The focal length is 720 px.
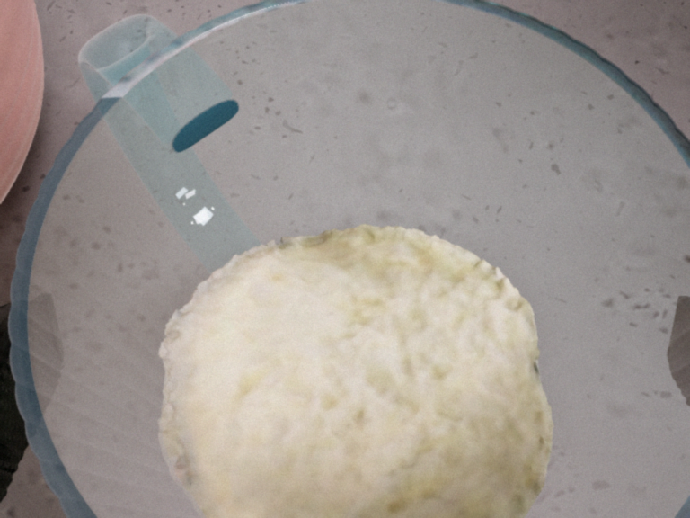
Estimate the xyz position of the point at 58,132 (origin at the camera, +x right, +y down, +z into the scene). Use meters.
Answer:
(-0.086, -0.038, 0.216)

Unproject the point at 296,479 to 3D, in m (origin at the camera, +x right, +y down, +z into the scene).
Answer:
(-0.008, 0.038, 0.124)

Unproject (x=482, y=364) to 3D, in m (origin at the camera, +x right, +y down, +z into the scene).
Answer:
(0.025, 0.020, 0.133)

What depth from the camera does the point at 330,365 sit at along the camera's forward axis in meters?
0.13

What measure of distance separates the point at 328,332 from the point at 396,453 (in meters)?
0.03

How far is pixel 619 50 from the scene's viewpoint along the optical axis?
0.23 metres

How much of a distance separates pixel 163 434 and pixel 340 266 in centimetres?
4.6

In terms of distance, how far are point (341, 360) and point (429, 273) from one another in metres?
0.03

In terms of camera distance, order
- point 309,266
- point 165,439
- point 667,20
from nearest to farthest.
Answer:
point 165,439 < point 309,266 < point 667,20

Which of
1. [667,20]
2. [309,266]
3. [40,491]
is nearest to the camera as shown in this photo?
[309,266]

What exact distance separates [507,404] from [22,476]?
12.0cm

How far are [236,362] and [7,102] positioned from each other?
3.17 inches

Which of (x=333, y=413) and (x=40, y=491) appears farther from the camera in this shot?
(x=40, y=491)

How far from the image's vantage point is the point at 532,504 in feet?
0.41

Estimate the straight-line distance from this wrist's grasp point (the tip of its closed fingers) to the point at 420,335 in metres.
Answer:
0.03

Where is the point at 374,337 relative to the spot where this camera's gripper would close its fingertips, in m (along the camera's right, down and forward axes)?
(0.002, 0.003, 0.029)

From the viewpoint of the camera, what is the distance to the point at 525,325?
0.14 meters

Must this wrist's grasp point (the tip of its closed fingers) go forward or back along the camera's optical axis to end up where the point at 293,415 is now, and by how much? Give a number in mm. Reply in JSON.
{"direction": "forward", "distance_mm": 22}

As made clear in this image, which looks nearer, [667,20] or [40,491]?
[40,491]

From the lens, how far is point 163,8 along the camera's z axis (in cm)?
23.6

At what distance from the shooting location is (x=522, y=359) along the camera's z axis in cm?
13.6

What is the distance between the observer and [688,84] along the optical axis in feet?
0.73

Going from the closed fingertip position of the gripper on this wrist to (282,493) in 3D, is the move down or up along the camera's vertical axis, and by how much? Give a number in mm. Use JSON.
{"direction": "down", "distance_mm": 28}

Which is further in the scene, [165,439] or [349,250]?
[349,250]

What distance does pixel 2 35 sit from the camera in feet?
0.48

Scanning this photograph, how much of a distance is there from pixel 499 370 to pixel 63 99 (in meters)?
0.16

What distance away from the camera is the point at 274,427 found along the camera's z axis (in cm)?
12.6
